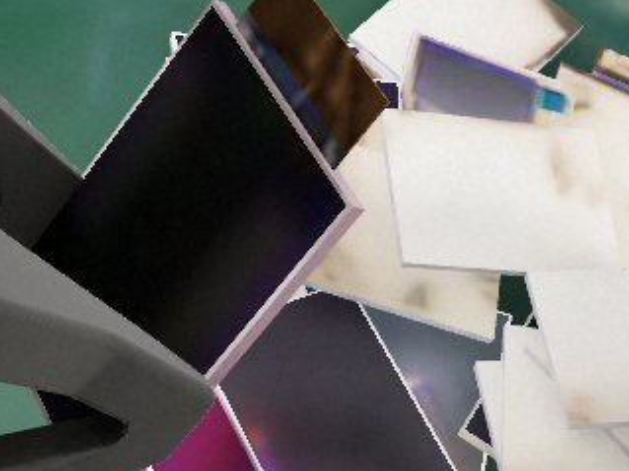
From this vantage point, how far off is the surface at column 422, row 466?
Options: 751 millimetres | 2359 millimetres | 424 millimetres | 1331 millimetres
424 millimetres
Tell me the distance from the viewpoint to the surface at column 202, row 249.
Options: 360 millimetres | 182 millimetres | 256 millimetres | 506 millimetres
256 millimetres
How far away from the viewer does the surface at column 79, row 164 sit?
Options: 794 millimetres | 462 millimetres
462 millimetres
